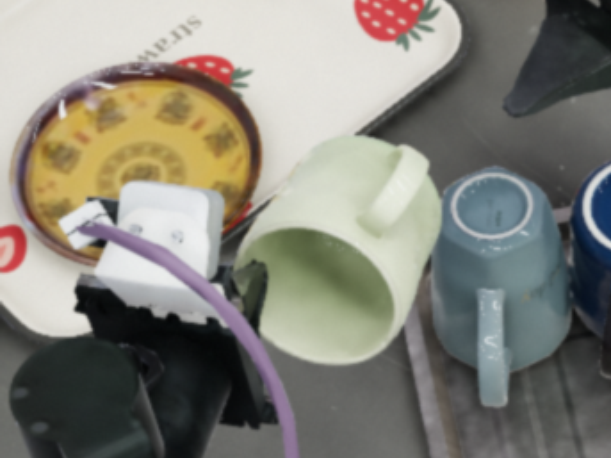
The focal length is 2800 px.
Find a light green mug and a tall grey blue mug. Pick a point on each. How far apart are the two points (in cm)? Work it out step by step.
Light green mug: pixel (350, 300), depth ≈ 144.6 cm
Tall grey blue mug: pixel (487, 234), depth ≈ 157.4 cm
Gap across the image ≈ 7.8 cm
Depth gap = 157.4 − 144.6 = 12.8 cm
Total distance = √(gap across the image² + depth gap²) = √(7.8² + 12.8²) = 15.0 cm
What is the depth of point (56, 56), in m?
1.790
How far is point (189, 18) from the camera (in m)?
1.803
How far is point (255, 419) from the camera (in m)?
1.344
